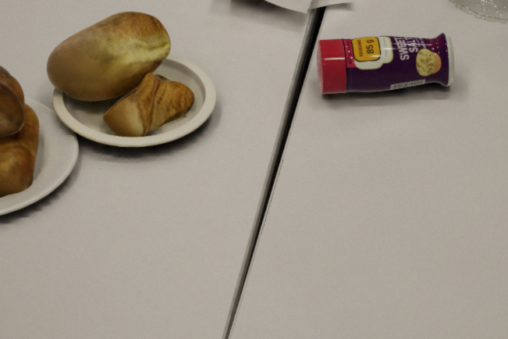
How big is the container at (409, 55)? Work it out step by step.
Physical size ≈ 9.8 cm
Opposite edges: (345, 65), (453, 59)
Apparent size = √((453 − 345)² + (65 − 59)²) = 108 px
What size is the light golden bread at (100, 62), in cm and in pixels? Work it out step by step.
Physical size ≈ 11.2 cm
Opposite edges: (54, 86), (166, 30)
Apparent size = √((166 − 54)² + (86 − 30)²) = 125 px
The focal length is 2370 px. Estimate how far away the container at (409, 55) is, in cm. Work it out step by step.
Distance = focal length × physical size / apparent size = 2370 × 9.8 / 108 = 215.1 cm
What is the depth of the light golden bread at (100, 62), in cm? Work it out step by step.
Distance = focal length × physical size / apparent size = 2370 × 11.2 / 125 = 212.4 cm
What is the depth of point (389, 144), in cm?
209.2
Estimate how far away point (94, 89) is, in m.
2.100
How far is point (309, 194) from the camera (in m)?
2.033
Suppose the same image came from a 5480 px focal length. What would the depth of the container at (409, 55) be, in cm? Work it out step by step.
Distance = focal length × physical size / apparent size = 5480 × 9.8 / 108 = 497.3 cm
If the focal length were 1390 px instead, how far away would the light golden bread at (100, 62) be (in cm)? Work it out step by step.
Distance = focal length × physical size / apparent size = 1390 × 11.2 / 125 = 124.5 cm
